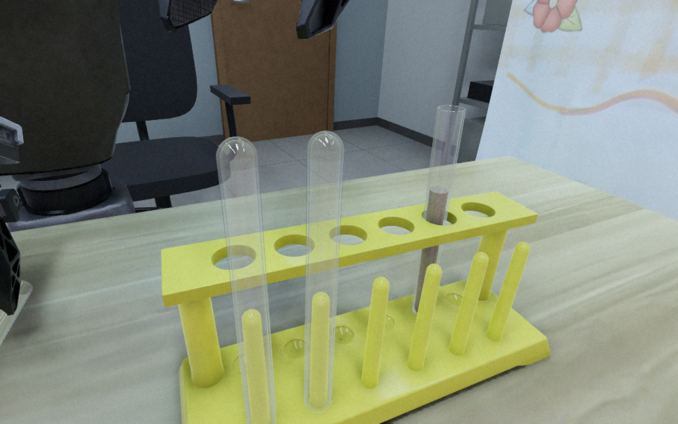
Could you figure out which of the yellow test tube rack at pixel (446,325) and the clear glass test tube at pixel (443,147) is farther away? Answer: It would be the yellow test tube rack.
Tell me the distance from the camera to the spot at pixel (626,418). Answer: The depth is 216 mm.
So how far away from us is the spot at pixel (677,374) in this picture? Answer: It's 245 mm away.
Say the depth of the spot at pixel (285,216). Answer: It's about 415 mm away.
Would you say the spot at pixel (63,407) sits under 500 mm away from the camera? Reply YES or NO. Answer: YES
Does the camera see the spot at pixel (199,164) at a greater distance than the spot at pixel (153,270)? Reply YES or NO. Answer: YES
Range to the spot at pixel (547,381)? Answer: Its depth is about 236 mm.
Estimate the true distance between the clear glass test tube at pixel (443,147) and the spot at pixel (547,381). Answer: Around 168 mm, point to point.
